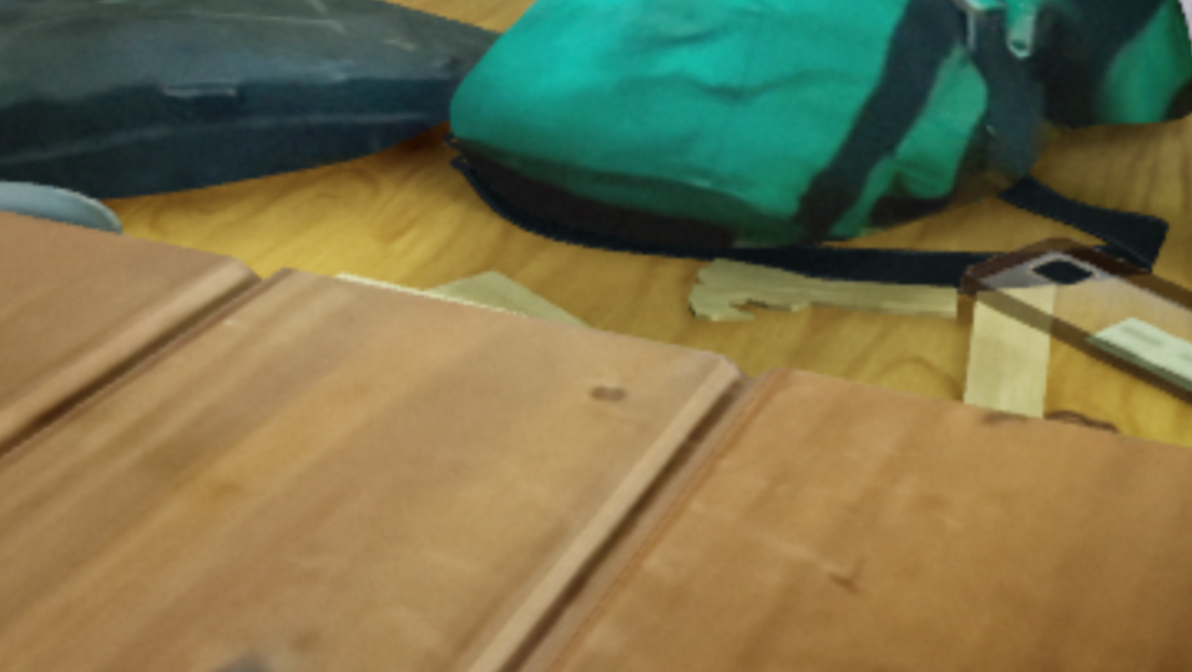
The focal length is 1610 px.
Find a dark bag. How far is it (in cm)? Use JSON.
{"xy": [246, 107], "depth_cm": 81.8}
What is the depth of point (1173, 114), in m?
0.971
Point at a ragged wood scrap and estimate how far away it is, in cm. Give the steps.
Location: (796, 296)
Opposite edges: (692, 289), (956, 289)
Size in pixels = 956 - 692 = 264 px
Actual size ≈ 12.7 cm
Depth = focal length * actual size / size in pixels = 1610 * 12.7 / 264 = 77.5 cm
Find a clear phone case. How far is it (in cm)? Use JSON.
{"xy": [1097, 299], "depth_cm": 76.5}
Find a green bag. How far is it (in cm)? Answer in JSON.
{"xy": [759, 28], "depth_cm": 77.0}
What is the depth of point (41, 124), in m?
0.786
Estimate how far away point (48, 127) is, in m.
0.787
